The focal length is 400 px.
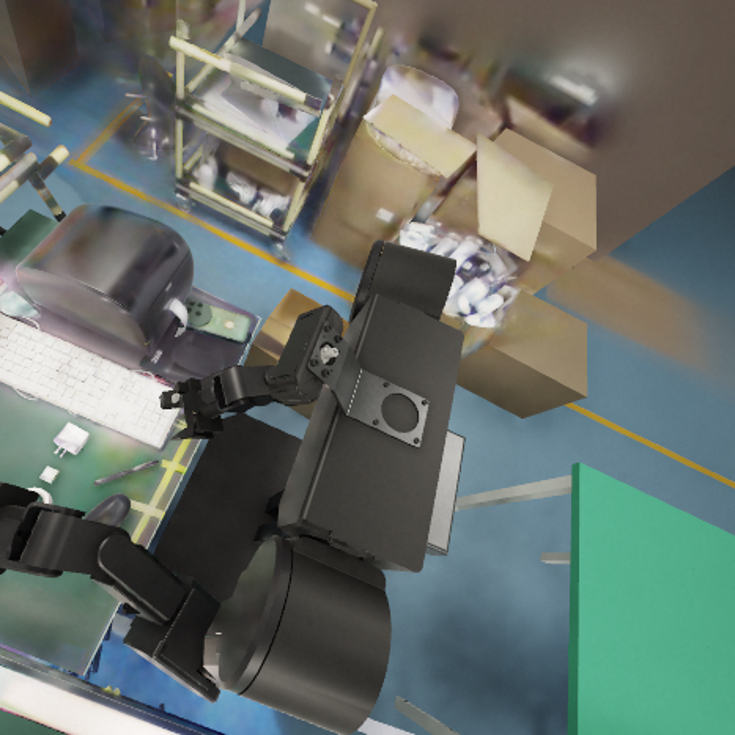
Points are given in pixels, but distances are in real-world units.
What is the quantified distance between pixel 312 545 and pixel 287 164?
1591mm

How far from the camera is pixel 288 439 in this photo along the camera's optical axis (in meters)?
1.358

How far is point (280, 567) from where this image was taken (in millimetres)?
297

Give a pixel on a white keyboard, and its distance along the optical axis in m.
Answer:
[123, 413], 0.720 m

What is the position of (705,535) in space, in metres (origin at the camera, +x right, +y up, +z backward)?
(0.872, -0.470, -1.312)

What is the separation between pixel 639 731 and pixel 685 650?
242 mm

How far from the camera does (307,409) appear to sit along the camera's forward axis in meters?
1.631

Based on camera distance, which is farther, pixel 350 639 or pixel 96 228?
pixel 96 228

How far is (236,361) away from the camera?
892mm

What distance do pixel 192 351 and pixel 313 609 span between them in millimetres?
709

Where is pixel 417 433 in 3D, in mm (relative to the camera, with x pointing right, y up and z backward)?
(36, -65, -394)

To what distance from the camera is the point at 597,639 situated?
3.327 feet

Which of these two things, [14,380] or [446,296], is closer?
[446,296]

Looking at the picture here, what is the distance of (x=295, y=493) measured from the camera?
14.50 inches

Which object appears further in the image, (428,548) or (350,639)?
(428,548)

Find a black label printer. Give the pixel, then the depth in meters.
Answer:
[82,262], 0.627 meters

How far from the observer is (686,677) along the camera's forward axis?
1.079 meters

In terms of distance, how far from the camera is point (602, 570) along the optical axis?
1.104m

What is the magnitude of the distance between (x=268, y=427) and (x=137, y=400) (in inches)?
24.82

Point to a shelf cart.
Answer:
[262,181]
